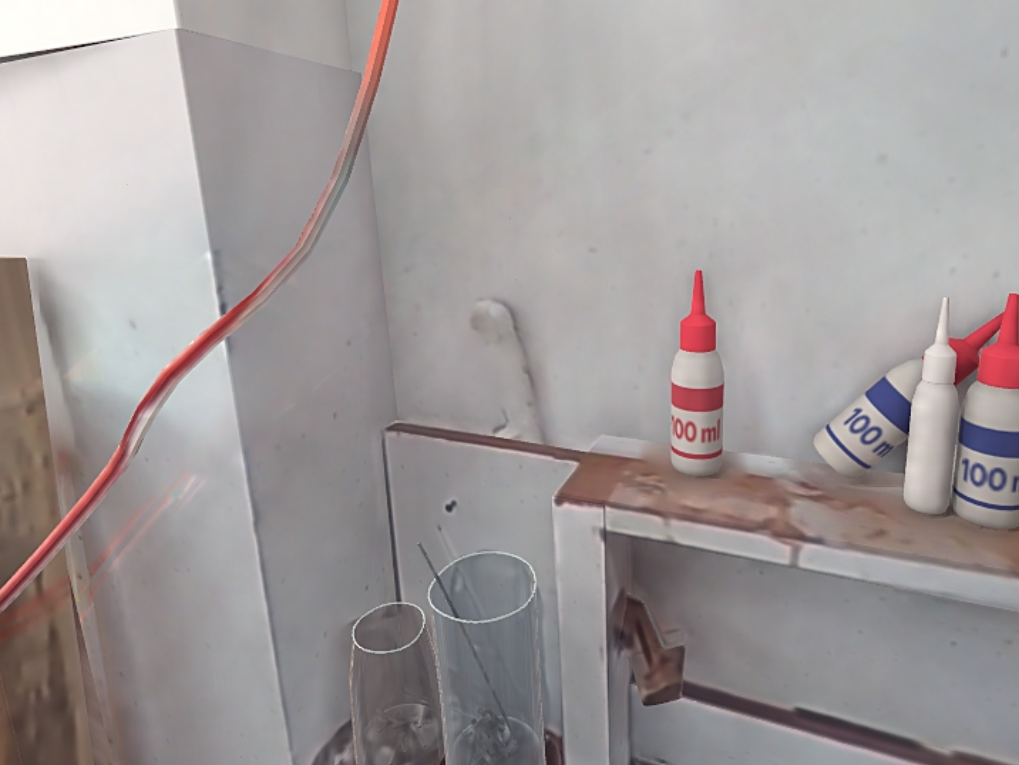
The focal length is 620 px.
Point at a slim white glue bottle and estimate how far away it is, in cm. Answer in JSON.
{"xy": [932, 401], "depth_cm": 38.0}
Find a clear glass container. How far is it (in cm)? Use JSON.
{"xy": [467, 611], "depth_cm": 50.8}
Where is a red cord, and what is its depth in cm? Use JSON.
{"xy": [19, 580], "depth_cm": 35.7}
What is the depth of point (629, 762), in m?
0.538
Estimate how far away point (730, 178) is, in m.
0.457
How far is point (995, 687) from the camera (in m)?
0.432
